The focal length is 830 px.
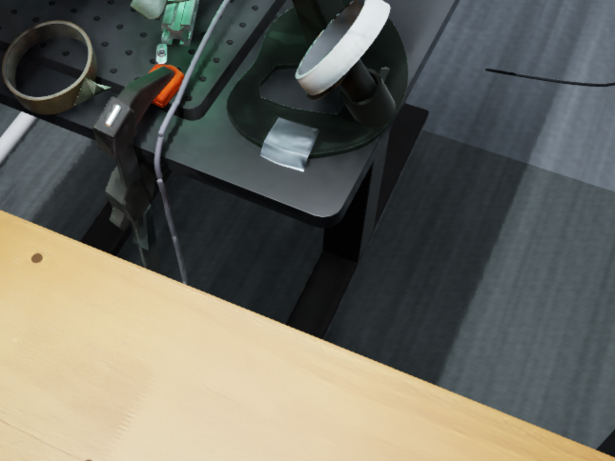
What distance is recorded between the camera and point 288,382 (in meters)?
0.557

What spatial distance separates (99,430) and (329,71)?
0.965 ft

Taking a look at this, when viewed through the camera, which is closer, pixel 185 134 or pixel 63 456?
pixel 63 456

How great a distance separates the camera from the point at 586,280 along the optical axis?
1619 mm

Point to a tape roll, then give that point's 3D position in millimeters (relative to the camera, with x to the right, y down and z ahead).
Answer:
(38, 31), at (-239, -177, 718)

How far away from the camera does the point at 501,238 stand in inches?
65.61

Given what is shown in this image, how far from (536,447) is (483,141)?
52.37 inches

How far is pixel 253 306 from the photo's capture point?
156.3 centimetres

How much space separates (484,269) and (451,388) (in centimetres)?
26.3

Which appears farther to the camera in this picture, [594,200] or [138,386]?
[594,200]

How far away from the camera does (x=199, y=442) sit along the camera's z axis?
0.531 m

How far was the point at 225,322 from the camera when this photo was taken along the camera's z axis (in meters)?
0.580

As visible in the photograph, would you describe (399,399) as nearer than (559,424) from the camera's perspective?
Yes

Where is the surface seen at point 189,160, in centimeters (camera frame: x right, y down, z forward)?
(-9.8, -5.8, 68.0)

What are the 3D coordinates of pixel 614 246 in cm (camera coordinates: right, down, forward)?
(59.8, 3.0, 166.5)

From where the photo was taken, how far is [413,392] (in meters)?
0.556

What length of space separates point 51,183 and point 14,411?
124.3 centimetres

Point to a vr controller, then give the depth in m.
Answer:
(356, 27), 0.584 m

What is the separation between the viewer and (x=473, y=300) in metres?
1.586
